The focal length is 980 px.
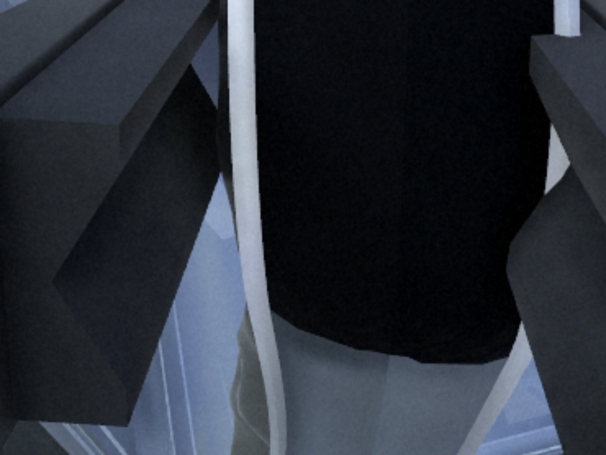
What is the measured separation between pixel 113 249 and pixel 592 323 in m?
0.034

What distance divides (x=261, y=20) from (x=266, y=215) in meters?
0.018

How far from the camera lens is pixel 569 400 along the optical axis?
2.55 inches

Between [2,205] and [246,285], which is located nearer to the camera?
[2,205]

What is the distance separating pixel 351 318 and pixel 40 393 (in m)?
0.037

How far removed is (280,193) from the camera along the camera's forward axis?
0.289 feet

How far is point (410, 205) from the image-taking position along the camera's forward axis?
8.7 centimetres

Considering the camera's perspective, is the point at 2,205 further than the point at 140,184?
No

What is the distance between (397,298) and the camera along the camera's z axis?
92 millimetres

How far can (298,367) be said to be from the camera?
109 mm

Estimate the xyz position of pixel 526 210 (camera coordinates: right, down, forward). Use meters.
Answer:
(0.020, -0.002, 0.087)

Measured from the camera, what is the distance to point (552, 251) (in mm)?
80

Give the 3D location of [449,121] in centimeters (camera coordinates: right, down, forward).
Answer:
(1.3, -0.9, 8.4)

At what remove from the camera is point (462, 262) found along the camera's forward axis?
8.9cm

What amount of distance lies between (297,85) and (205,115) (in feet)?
0.086

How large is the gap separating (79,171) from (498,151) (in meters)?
0.041

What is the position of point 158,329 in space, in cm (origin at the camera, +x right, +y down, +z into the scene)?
(-1.1, 0.8, 7.5)

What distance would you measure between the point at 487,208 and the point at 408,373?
0.024 m

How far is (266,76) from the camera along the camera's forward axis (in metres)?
0.085

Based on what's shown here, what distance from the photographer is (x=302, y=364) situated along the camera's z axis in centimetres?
10.7

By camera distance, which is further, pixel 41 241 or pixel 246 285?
pixel 246 285
